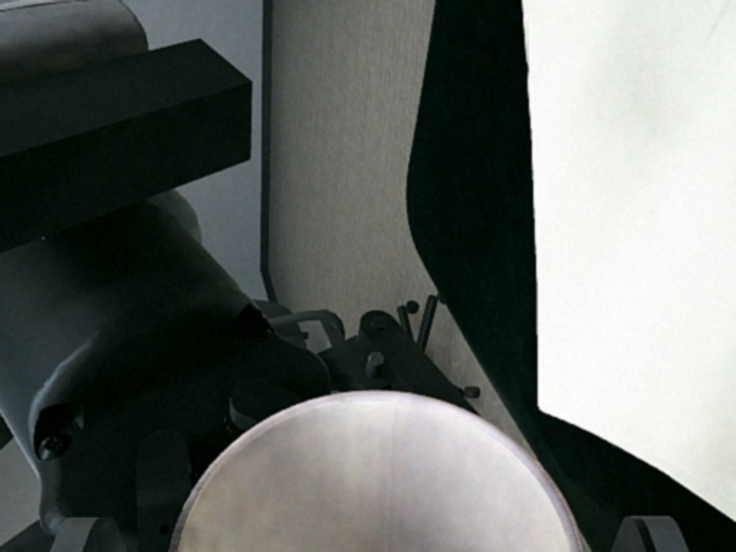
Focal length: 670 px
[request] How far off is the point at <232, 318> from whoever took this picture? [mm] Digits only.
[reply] 192
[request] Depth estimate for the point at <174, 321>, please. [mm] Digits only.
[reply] 174
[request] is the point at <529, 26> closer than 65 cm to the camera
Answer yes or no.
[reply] yes
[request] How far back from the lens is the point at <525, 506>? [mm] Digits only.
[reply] 137
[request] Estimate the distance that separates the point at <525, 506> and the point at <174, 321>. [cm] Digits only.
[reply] 9.7
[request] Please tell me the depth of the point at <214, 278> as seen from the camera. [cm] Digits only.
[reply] 18.9
